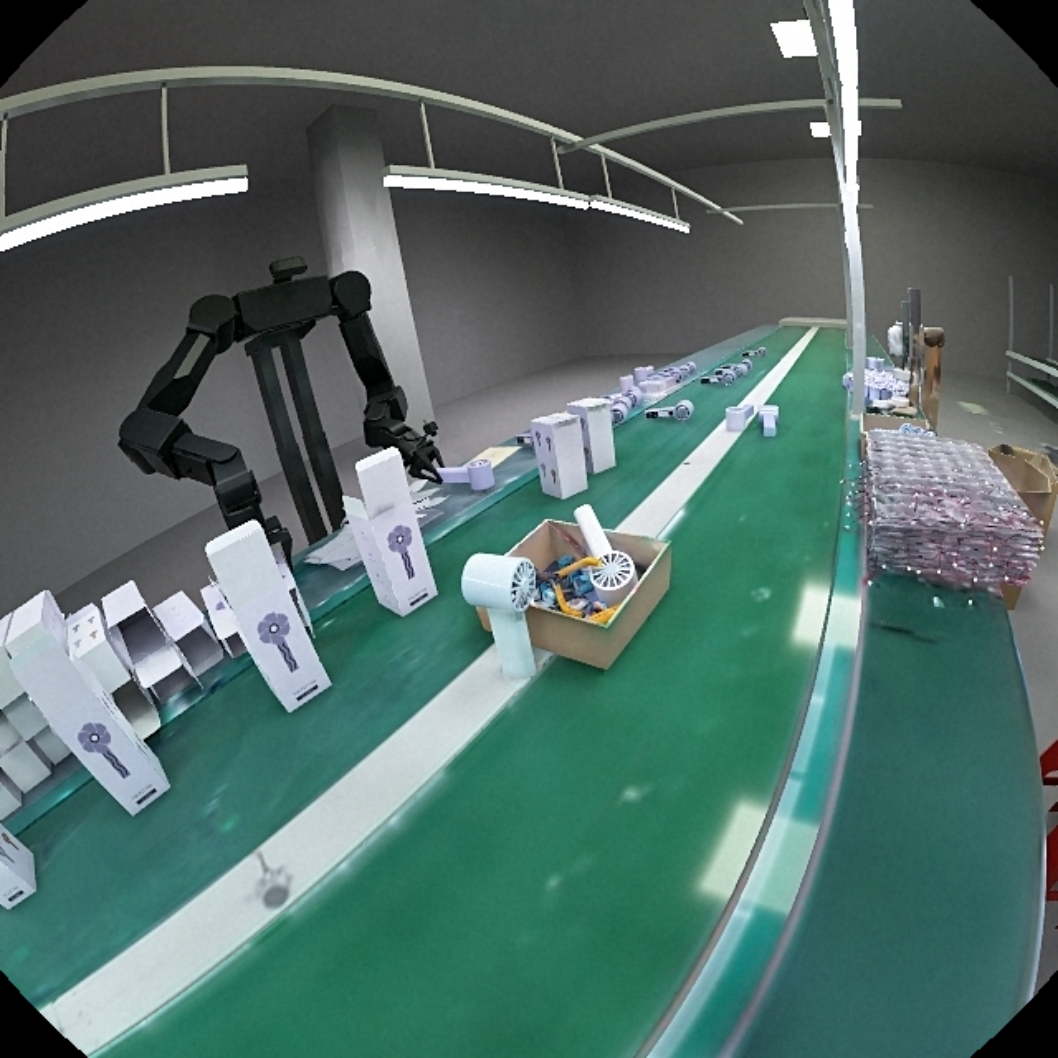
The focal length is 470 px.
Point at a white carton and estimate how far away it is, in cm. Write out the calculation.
Location: (569, 458)
Edge pixels: (554, 413), (566, 497)
Span in the image = √((566 - 554)² + (497 - 413)²) = 85 px
Physical span ≈ 17.8 cm
Distance from the camera = focal length × physical span / span in the image = 470 × 17.8 / 85 = 98.4 cm
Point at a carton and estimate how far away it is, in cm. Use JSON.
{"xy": [276, 633], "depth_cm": 49.8}
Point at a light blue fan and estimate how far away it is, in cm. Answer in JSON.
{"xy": [505, 604], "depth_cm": 45.9}
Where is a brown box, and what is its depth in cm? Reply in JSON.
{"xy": [590, 640], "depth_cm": 51.0}
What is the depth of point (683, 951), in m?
0.232
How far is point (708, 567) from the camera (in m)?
0.673
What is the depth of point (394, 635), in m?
0.650
